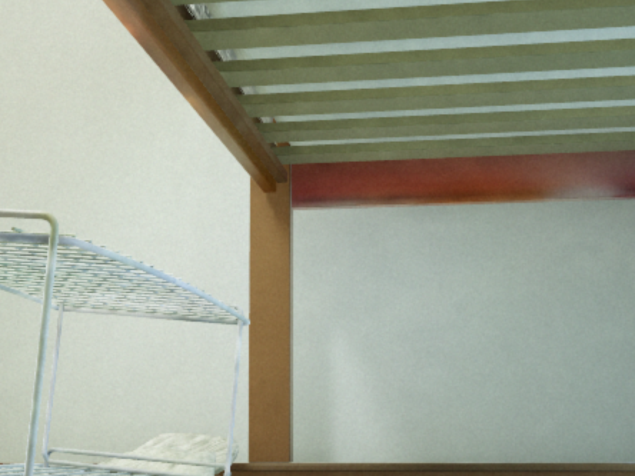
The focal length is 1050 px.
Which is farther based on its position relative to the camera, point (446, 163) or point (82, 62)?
point (82, 62)

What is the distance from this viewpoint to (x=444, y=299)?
1.996 metres

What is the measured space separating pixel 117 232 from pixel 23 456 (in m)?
0.483

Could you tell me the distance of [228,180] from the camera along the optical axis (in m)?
2.098

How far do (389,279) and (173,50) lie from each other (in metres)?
0.891

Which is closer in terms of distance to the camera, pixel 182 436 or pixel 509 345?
pixel 182 436

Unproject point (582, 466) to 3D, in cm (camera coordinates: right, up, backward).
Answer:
(44.5, -38.4, -174.8)

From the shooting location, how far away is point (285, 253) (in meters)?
1.888

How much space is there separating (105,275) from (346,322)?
3.614ft

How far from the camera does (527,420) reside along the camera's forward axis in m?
1.935

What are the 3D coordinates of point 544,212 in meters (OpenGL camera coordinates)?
(0.431, 0.049, -2.001)

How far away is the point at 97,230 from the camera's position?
211.6cm

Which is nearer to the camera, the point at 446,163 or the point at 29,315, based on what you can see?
the point at 446,163

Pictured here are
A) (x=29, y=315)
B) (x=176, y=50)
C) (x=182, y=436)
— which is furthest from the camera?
(x=29, y=315)

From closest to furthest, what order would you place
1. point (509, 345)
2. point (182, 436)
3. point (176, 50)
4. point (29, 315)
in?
point (176, 50) → point (182, 436) → point (509, 345) → point (29, 315)

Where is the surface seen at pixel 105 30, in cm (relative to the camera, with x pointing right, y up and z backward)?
(-44.2, 43.1, -219.3)

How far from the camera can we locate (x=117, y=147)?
2142 millimetres

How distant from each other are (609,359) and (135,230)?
0.954 m

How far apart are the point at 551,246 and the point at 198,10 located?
2.954ft

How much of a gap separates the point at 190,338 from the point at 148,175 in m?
0.345

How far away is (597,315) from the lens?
1953 millimetres

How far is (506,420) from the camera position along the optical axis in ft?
6.365

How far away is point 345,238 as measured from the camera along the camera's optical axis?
2044 mm
